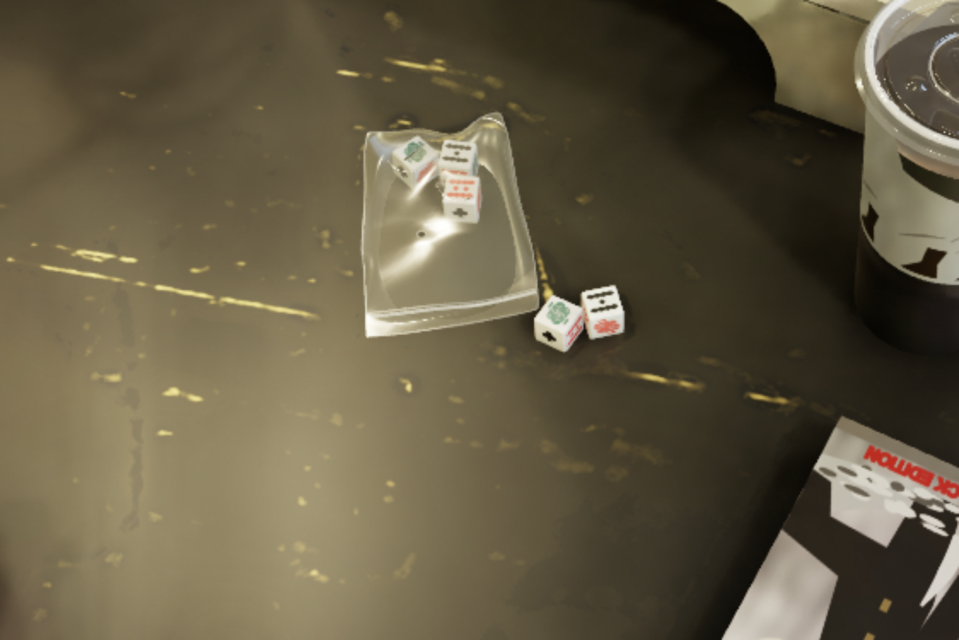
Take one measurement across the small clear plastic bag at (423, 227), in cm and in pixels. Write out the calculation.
Real size ≈ 7.5 cm
Edge pixels: (361, 237), (523, 212)
Apparent size = √((523 - 361)² + (237 - 212)²) = 164 px
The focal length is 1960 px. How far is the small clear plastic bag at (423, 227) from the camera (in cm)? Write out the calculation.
Depth = focal length · real size / apparent size = 1960 · 7.5 / 164 = 89.6 cm
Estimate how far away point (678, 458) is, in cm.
83.0
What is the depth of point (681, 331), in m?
0.867
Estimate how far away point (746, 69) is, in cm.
95.2
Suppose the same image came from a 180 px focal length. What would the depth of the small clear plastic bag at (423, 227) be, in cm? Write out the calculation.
Depth = focal length · real size / apparent size = 180 · 7.5 / 164 = 8.2 cm
